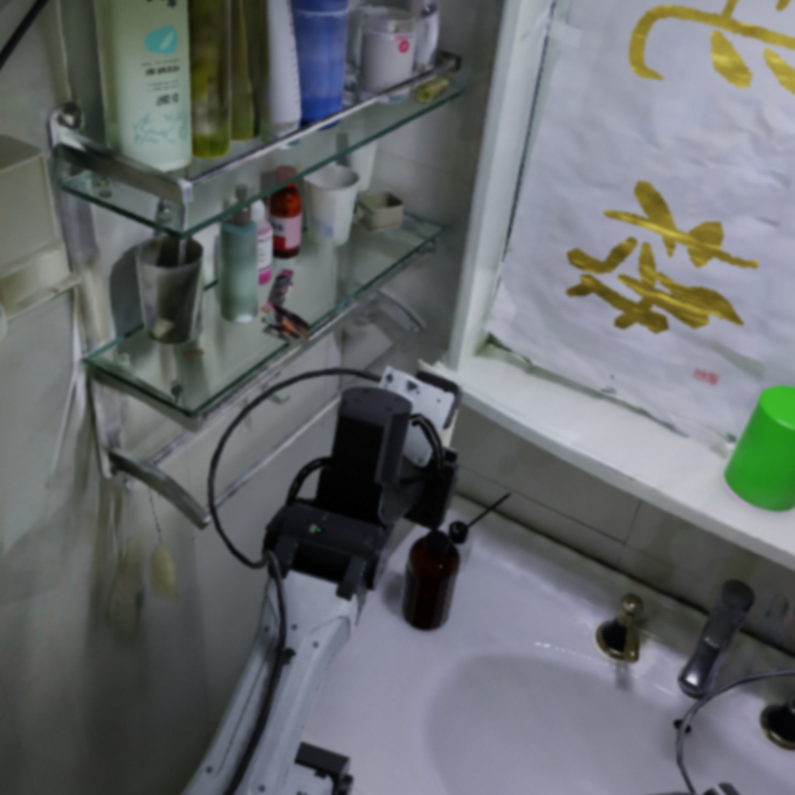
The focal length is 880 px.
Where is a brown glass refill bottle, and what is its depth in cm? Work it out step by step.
Location: (430, 600)
Endpoints: (403, 579), (453, 589)
Span in the image = √((453 − 403)² + (589 − 579)²) = 51 px
Real span ≈ 6.8 cm
Depth = focal length × real span / span in the image = 880 × 6.8 / 51 = 117.3 cm
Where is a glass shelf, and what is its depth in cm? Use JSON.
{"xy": [361, 262], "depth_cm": 104.0}
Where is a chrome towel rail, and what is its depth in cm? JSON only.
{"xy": [149, 474], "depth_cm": 91.7}
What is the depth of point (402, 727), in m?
1.095
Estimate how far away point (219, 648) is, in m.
1.379
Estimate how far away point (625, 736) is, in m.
1.193
